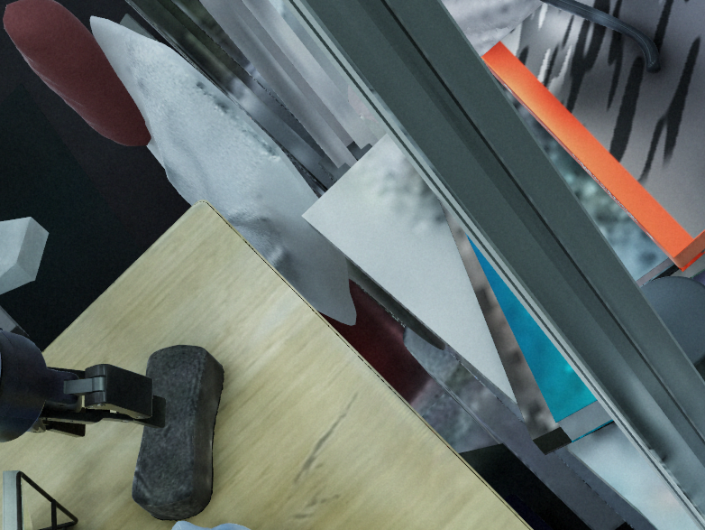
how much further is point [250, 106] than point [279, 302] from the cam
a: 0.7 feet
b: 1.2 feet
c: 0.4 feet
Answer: b
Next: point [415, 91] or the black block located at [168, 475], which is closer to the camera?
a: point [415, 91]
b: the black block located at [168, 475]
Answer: a
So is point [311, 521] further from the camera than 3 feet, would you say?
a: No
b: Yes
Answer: b
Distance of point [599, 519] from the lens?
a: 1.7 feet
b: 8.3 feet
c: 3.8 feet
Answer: b
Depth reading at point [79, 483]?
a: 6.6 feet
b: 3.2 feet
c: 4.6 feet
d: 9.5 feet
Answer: a
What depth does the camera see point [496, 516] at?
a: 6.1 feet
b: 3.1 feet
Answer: a
